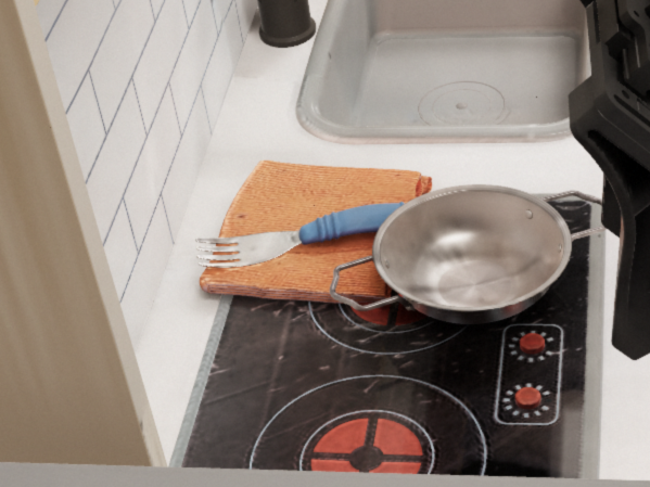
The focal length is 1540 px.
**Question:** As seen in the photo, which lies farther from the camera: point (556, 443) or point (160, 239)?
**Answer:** point (160, 239)

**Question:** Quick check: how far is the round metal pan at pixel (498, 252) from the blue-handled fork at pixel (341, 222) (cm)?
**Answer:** 8.3

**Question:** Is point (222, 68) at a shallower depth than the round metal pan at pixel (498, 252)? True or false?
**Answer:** False

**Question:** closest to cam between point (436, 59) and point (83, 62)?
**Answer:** point (83, 62)

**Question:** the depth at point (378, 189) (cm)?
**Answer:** 83.3

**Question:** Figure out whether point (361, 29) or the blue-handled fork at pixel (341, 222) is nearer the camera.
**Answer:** blue-handled fork at pixel (341, 222)

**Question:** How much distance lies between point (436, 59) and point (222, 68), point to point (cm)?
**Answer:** 18.9

